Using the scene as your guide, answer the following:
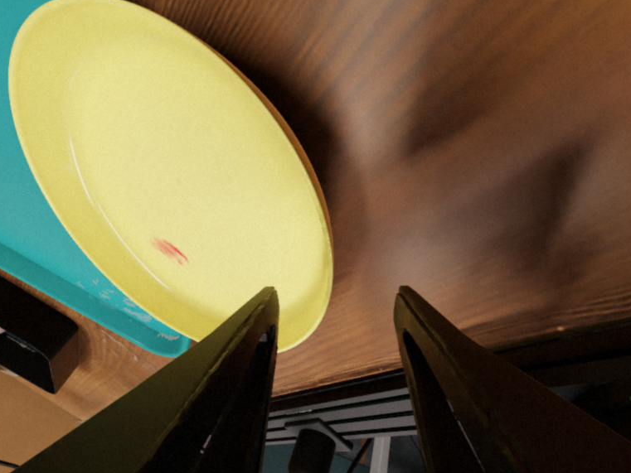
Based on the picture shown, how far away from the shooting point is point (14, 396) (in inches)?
27.80

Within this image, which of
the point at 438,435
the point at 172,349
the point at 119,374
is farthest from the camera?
the point at 119,374

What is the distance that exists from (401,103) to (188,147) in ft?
0.332

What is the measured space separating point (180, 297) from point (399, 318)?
0.586 ft

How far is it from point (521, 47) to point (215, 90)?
117mm

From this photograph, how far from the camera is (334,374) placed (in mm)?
246

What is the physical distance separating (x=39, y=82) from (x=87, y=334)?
367 mm

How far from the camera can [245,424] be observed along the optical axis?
0.077 meters

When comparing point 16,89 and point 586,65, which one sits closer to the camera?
point 586,65

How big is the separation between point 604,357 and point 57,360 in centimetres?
53.7

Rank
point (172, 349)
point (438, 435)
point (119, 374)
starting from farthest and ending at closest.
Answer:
point (119, 374) → point (172, 349) → point (438, 435)

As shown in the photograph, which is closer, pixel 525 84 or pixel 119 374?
pixel 525 84

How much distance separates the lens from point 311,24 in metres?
0.111

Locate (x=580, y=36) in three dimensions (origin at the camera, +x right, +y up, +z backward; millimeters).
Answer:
(89, 67, -85)

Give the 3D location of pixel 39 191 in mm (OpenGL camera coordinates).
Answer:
(-217, 36, -236)

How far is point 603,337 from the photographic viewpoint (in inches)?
5.14

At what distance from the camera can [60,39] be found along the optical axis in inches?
4.81

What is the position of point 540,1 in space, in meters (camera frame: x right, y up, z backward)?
(0.074, 0.077, -0.084)

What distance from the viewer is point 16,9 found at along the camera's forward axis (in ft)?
0.497

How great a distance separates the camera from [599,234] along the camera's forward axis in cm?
11.3

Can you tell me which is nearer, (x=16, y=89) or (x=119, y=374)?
(x=16, y=89)

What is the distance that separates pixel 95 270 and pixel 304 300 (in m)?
0.233

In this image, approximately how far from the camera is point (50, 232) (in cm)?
26.6
